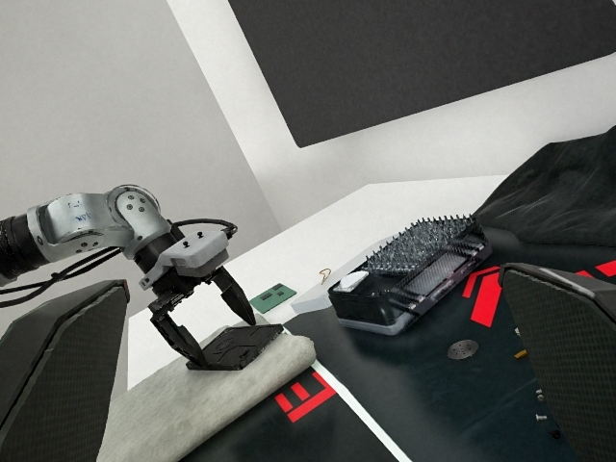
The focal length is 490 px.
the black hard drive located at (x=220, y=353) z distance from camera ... 523 millimetres.
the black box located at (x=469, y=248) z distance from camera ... 472 millimetres.
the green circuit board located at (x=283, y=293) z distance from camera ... 661 millimetres.
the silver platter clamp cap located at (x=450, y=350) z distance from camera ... 363 millimetres.
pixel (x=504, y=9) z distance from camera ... 574 millimetres.
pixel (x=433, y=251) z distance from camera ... 459 millimetres.
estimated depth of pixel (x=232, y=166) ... 1971 millimetres.
